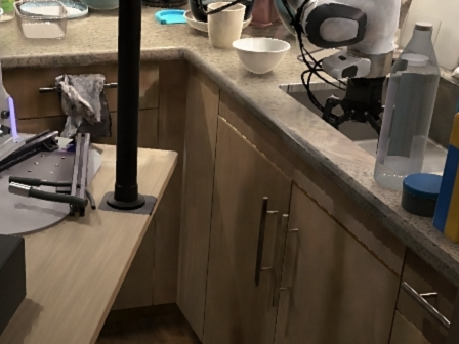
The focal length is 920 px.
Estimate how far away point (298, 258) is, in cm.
182.4
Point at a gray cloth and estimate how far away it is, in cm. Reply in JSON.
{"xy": [79, 106], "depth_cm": 219.3}
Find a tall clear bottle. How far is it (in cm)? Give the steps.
Pixel: (405, 160)
Edge pixels: (393, 189), (425, 22)
Size in the image = sqrt((425 - 393)**2 + (189 - 22)**2) = 170 px
Actual size ~ 26.2 cm
Depth = focal length * actual size / size in the image = 920 * 26.2 / 170 = 141.8 cm
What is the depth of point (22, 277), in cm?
120.4
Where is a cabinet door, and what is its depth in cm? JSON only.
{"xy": [241, 177], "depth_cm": 205.9}
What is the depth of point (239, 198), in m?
2.086
